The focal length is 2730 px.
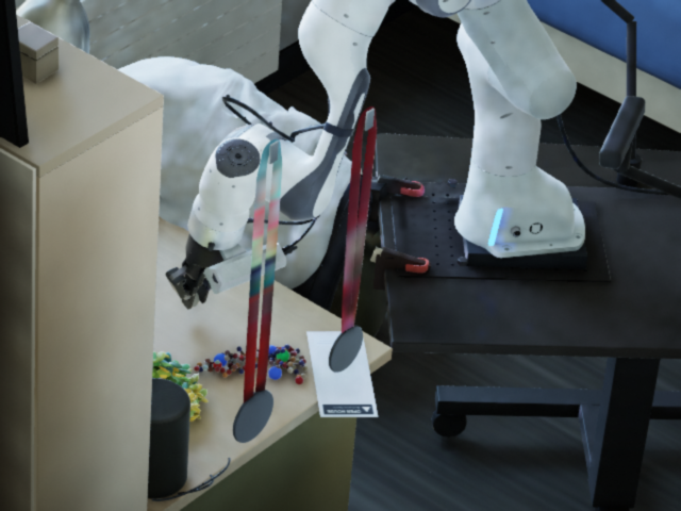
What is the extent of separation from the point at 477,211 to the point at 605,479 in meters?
0.719

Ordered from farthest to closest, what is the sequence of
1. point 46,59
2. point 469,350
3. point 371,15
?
1. point 469,350
2. point 371,15
3. point 46,59

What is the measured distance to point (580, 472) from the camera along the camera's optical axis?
17.613ft

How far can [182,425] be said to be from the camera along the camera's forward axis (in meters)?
4.029

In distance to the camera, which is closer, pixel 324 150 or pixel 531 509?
pixel 324 150

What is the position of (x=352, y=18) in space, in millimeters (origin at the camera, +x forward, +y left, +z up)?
(4160, -19, 361)

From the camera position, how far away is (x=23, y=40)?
3586 mm

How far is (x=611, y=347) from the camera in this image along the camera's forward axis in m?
4.494

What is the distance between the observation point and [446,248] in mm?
4673

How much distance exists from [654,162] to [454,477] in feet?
2.592

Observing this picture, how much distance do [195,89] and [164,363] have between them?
56.5 centimetres

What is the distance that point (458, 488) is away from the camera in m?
5.306

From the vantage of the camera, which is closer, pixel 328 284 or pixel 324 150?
pixel 324 150

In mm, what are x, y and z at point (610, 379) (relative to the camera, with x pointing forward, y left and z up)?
(4959, -491, -225)

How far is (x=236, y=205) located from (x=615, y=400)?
107.0 centimetres

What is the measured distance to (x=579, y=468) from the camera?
5.376 meters

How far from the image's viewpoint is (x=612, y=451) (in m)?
5.032

